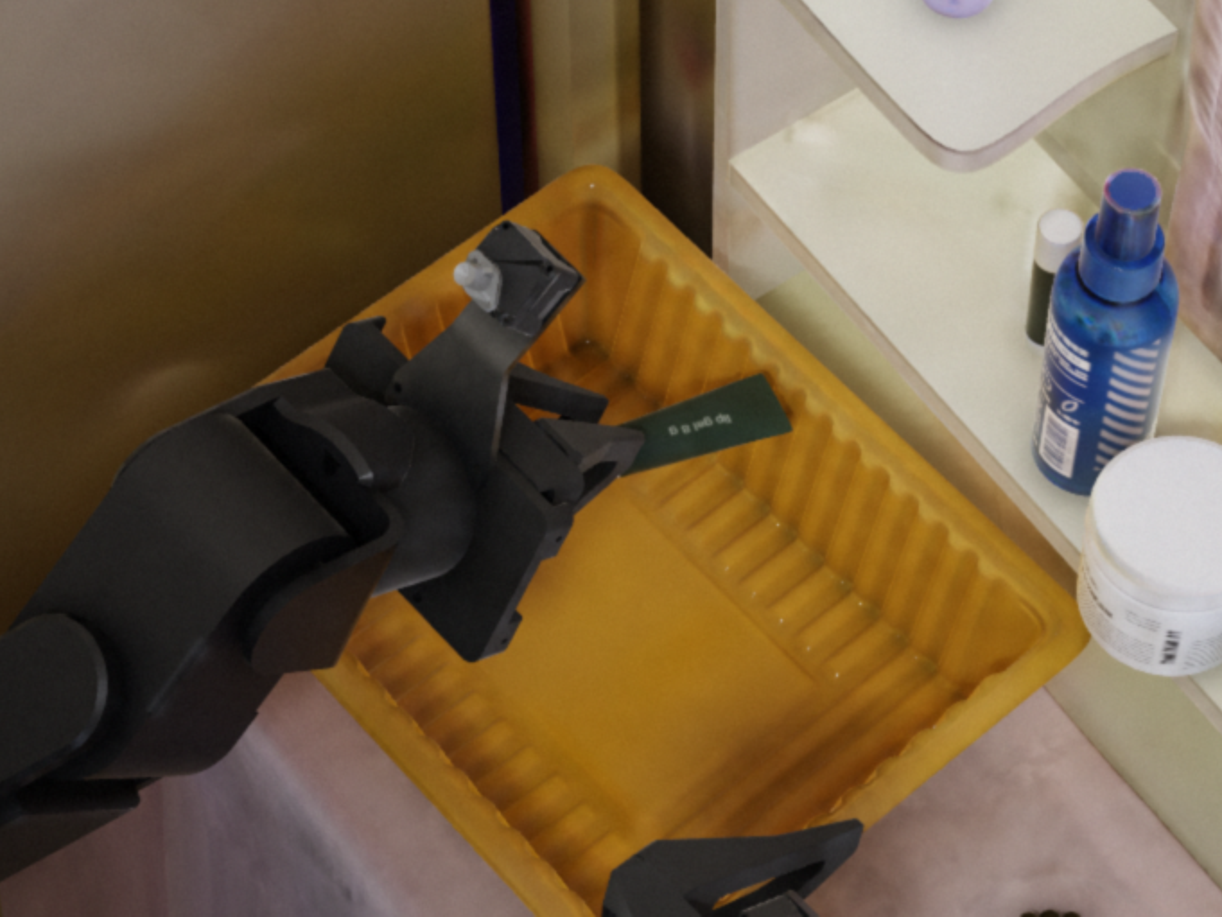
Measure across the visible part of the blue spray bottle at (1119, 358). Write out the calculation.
True span: about 4.0 cm
Endpoints: (1044, 346), (1166, 367)
Span in pixels = sqrt((1166 - 1044)^2 + (367 - 346)^2) = 124 px
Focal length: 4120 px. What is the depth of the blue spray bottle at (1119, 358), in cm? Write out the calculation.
Depth = focal length * true span / span in pixels = 4120 * 4.0 / 124 = 132.9 cm
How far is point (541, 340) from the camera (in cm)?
151.8
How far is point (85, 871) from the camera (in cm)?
163.2
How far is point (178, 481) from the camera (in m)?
1.240
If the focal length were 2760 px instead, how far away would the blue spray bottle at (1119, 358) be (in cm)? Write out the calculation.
Depth = focal length * true span / span in pixels = 2760 * 4.0 / 124 = 89.0 cm
